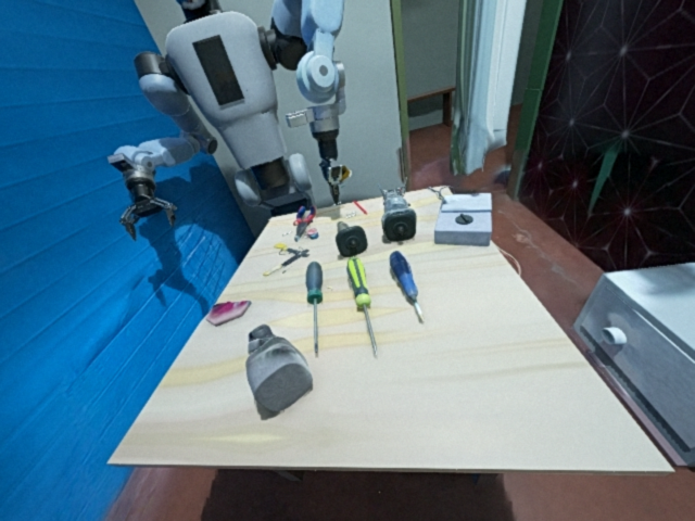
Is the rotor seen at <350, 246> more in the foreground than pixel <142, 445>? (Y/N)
N
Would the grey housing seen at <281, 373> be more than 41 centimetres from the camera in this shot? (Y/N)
N
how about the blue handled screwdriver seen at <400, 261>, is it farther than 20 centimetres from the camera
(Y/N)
Y
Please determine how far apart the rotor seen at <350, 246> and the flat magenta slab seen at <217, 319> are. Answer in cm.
~31.4 centimetres
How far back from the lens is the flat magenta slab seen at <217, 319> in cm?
~47.1 centimetres
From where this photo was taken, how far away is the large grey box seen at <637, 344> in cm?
~56.8 centimetres
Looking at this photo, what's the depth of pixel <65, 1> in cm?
~74.0 centimetres
